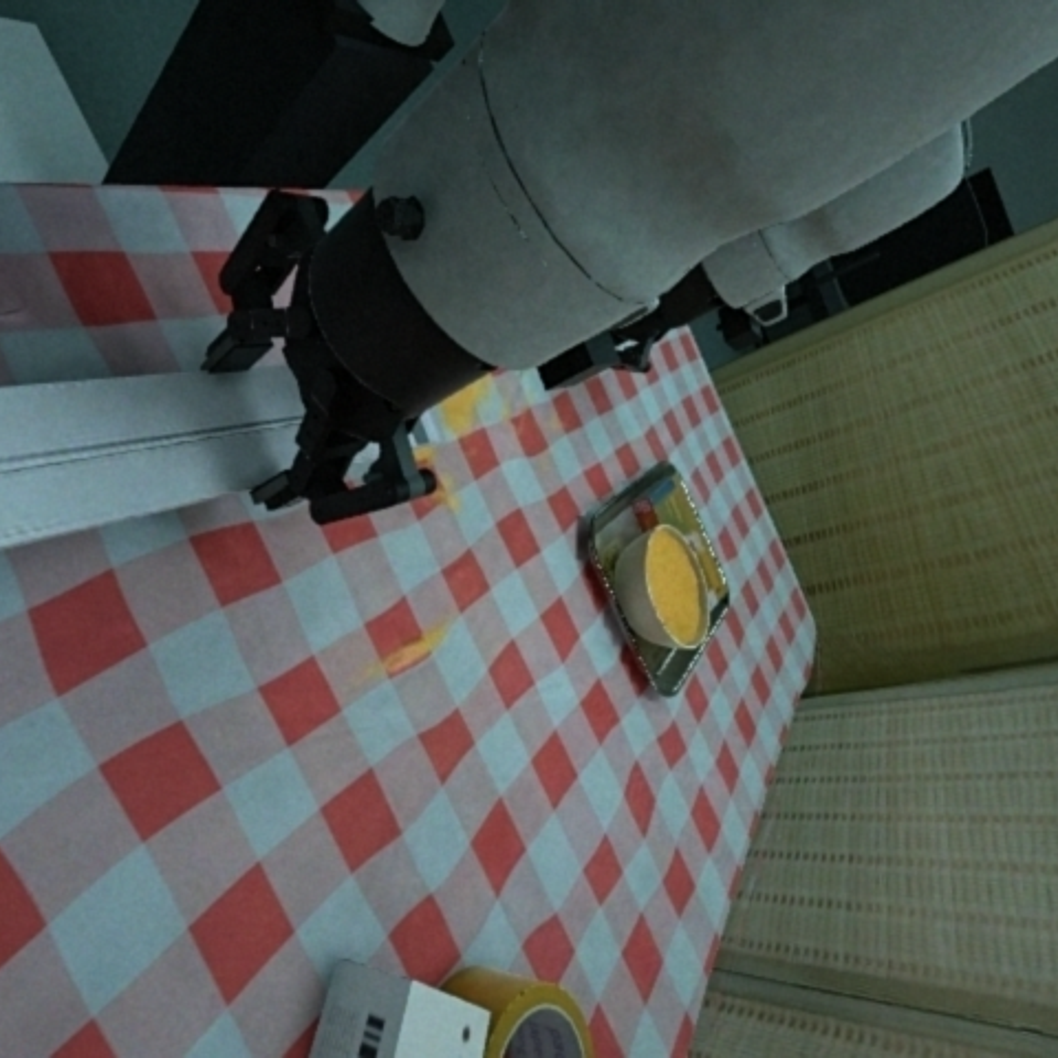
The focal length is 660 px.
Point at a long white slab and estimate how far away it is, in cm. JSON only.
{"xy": [201, 430], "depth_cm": 31.3}
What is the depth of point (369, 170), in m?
1.75
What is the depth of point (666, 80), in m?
0.14
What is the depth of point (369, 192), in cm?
21.2
